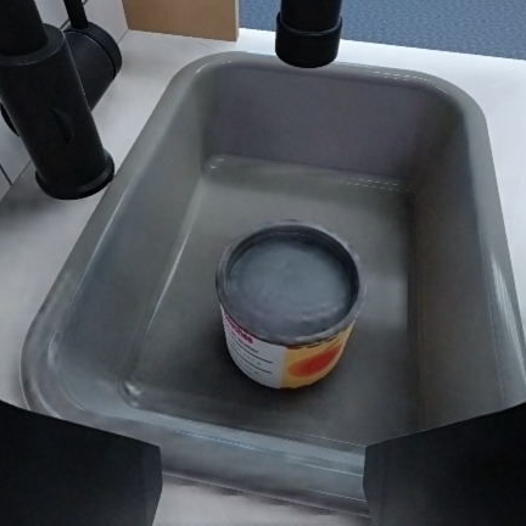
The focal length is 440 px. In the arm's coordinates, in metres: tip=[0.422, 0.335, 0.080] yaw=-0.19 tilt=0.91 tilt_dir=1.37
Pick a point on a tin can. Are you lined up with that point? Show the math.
Tin can: at (317, 362)
Going straight down, the gripper lands at: (260, 490)
Gap right in the image ≈ 0.025 m
Gap up in the image ≈ 0.056 m
Image right, in the arm's axes = (cos(yaw), sin(yaw)) = (cos(-0.19), sin(-0.19)) = (0.982, -0.189)
Image up, in the arm's axes = (-sin(yaw), cos(yaw)) = (0.189, 0.982)
Move = gap right * image right + gap up * image up = 0.025 * (0.982, -0.189) + 0.056 * (0.189, 0.982) = (0.035, 0.050) m
Goal = tip + move = (0.422, 0.335) + (0.035, 0.050) = (0.457, 0.385) m
Distance to move = sqrt(0.035^2 + 0.050^2) = 0.061 m
Lined up (within 0.02 m)? 0.061 >= 0.02, so no
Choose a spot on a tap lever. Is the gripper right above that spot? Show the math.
Tap lever: at (88, 31)
Going straight down, the gripper lands at: (260, 490)
Gap right in the image ≈ -0.076 m
Gap up in the image ≈ 0.175 m
Image right, in the arm's axes = (cos(yaw), sin(yaw)) = (cos(-0.19), sin(-0.19)) = (0.982, -0.189)
Image up, in the arm's axes = (-sin(yaw), cos(yaw)) = (0.189, 0.982)
Move = gap right * image right + gap up * image up = -0.076 * (0.982, -0.189) + 0.175 * (0.189, 0.982) = (-0.042, 0.186) m
Goal = tip + move = (0.422, 0.335) + (-0.042, 0.186) = (0.380, 0.521) m
Distance to move = sqrt((-0.042)^2 + 0.186^2) = 0.191 m
Lined up (within 0.02 m)? 0.191 >= 0.02, so no
